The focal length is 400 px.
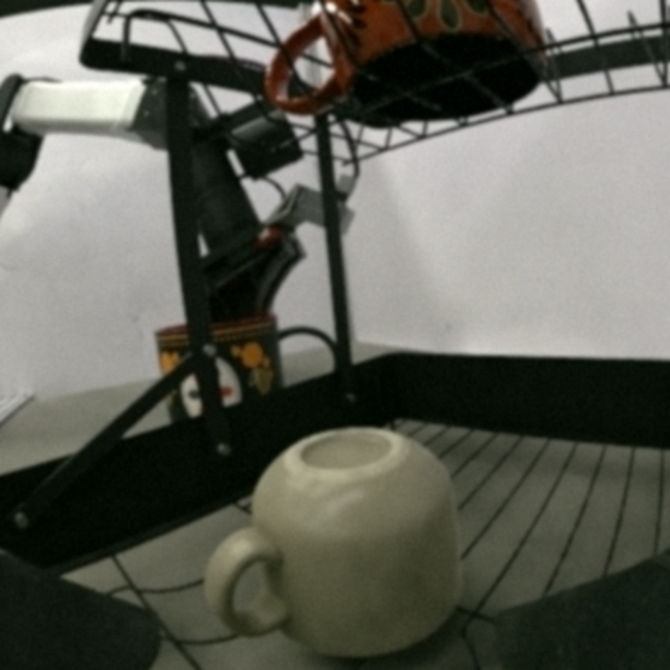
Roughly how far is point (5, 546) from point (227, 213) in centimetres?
29.7

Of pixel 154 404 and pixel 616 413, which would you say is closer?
pixel 154 404

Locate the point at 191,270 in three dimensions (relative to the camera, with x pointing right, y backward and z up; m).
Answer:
(-0.064, -0.173, 0.029)

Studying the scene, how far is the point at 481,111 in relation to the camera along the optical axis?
0.484ft

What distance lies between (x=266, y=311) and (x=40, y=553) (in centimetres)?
28.5

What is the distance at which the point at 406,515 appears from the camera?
0.09m

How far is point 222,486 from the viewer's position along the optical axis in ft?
0.63

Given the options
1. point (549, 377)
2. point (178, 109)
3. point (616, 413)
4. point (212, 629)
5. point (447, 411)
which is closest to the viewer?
point (212, 629)

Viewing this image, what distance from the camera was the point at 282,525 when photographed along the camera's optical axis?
0.10m

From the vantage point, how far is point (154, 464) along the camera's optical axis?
0.17 meters

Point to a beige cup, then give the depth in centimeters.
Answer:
[336, 561], 8.7 centimeters

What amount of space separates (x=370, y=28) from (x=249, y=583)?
0.22 meters

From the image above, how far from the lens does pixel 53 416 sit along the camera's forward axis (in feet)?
1.61

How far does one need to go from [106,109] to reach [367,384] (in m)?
0.37

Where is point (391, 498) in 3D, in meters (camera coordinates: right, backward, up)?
(0.014, -0.094, -0.040)

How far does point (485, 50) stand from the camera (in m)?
0.14

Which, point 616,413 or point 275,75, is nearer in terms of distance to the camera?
point 275,75

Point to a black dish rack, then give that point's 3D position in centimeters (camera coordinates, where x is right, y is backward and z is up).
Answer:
(36, 514), at (-12.2, -12.2, -7.3)

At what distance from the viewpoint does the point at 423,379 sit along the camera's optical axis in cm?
28.1
